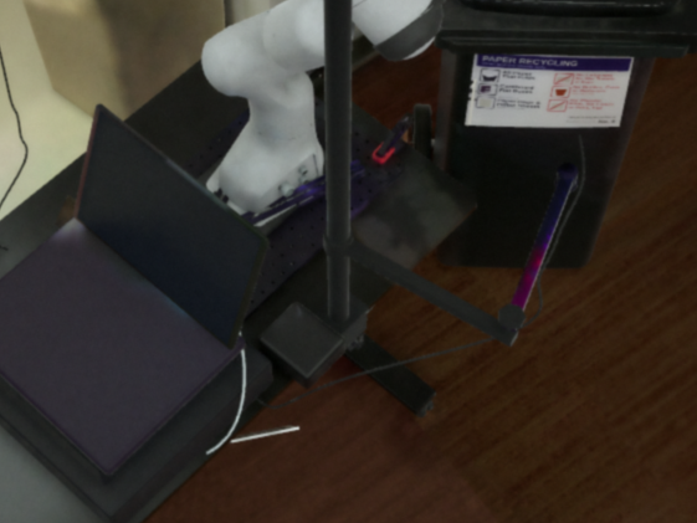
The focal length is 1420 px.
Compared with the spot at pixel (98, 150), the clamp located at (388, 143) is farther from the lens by 1.1 feet.
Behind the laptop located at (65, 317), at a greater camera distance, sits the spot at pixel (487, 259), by 3.7 feet.
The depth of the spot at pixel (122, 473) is 7.3 feet.
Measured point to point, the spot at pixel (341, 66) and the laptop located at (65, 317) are 2.3 feet apart.
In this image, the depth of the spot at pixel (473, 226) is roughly 10.6 feet.
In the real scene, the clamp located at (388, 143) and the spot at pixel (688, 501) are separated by 3.8 feet, point to point.
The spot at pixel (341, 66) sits 5.9 feet from the camera.
